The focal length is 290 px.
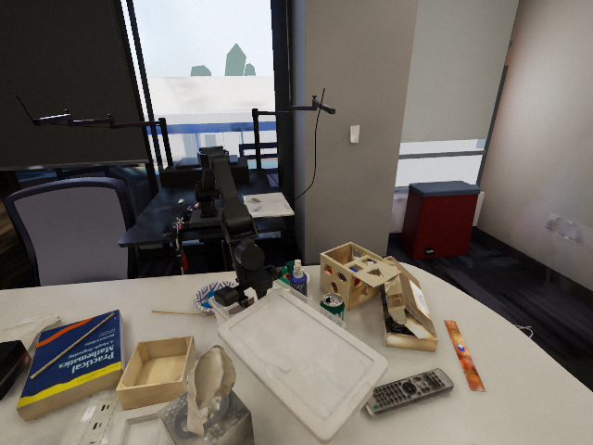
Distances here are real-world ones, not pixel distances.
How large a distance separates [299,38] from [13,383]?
6.937 feet

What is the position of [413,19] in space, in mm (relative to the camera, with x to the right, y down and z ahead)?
(722, -1253, 1793)

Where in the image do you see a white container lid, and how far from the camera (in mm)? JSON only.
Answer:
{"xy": [326, 392], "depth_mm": 527}

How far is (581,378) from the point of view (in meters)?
1.492

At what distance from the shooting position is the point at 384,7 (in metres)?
1.746

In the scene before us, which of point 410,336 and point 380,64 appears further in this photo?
point 380,64

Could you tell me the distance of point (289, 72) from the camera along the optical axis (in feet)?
7.173

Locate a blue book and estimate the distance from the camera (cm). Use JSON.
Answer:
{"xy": [94, 354], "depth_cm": 70.1}

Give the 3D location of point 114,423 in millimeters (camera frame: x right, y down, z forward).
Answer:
(-356, 392, 569)

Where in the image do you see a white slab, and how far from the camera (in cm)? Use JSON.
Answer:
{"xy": [273, 207], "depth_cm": 128.7}

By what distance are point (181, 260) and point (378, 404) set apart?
780 mm

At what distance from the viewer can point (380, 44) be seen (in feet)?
5.974

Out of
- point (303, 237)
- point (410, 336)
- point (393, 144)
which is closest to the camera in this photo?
point (410, 336)

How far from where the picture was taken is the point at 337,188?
7.063 feet

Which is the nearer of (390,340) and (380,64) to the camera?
(390,340)

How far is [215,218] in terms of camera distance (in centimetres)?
112.3

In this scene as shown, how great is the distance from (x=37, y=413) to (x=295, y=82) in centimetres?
222.8

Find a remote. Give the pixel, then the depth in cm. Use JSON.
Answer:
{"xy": [408, 387], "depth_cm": 62.9}

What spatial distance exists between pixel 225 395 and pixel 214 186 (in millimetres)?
718

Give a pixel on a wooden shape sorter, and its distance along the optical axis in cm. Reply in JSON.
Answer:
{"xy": [334, 262], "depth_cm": 88.3}

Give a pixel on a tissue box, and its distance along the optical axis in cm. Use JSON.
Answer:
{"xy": [201, 401], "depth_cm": 48.6}

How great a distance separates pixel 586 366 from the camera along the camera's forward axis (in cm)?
155.7

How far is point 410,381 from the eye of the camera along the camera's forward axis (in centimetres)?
64.3
